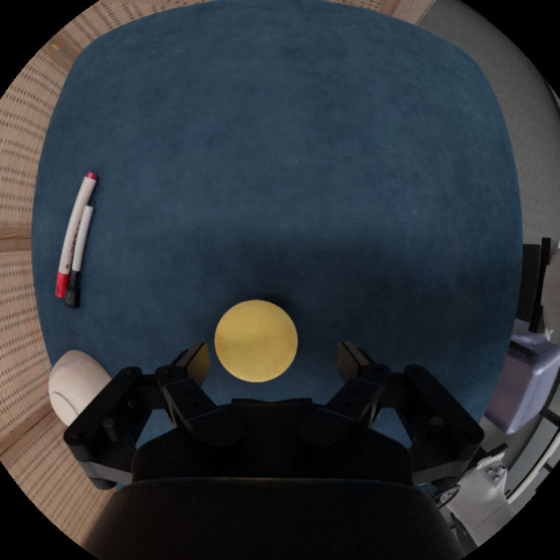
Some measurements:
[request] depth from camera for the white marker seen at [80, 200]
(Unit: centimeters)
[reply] Depth: 16.3 cm.
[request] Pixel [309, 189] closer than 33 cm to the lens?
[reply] Yes.
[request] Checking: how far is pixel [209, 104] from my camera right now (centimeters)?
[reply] Roughly 17.1 cm.
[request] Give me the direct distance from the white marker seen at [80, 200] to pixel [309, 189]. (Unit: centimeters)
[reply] It comes to 23.2 cm.
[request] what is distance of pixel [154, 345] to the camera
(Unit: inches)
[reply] The camera is 7.9 in from pixel [154, 345].
